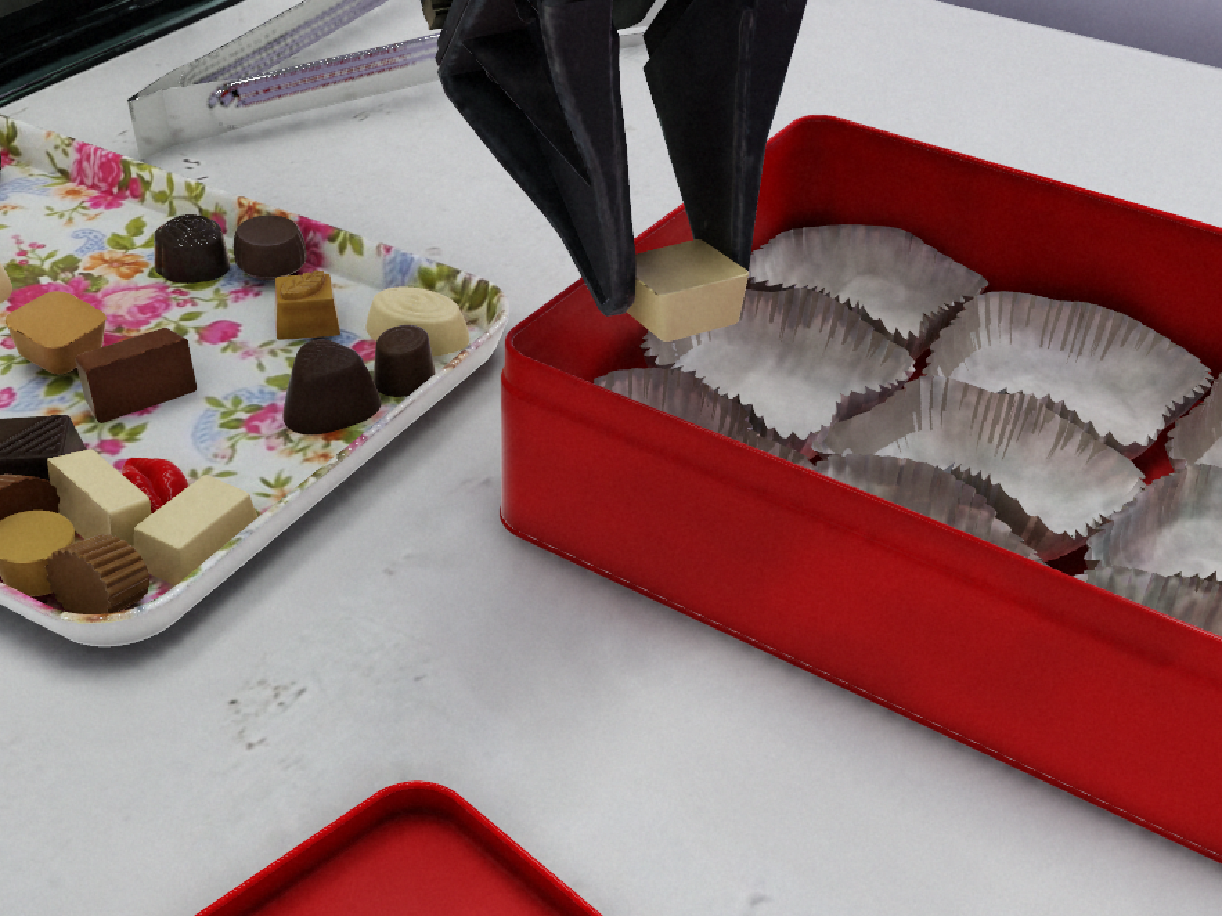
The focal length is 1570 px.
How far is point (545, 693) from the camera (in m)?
0.432
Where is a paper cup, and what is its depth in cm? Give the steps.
Position in the image: (1091, 389)
Endpoints: (956, 317), (1185, 411)
Span in the image = √((1185 − 956)² + (411 − 317)²) = 248 px
Real span ≈ 8.3 cm
Depth = focal length × real span ÷ span in the image = 1570 × 8.3 ÷ 248 = 52.5 cm
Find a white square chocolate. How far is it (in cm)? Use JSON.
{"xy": [694, 305], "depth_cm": 40.7}
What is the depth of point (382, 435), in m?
0.502
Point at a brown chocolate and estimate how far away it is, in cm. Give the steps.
Position in the image: (85, 585)
Endpoints: (52, 592), (143, 561)
Span in the image = √((143 − 52)² + (592 − 561)²) = 96 px
Real span ≈ 2.8 cm
Depth = focal length × real span ÷ span in the image = 1570 × 2.8 ÷ 96 = 45.8 cm
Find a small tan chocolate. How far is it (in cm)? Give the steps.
Position in the image: (307, 299)
Endpoints: (303, 274), (308, 337)
Span in the image = √((308 − 303)² + (337 − 274)²) = 63 px
Real span ≈ 2.3 cm
Depth = focal length × real span ÷ span in the image = 1570 × 2.3 ÷ 63 = 57.3 cm
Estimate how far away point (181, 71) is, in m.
0.685
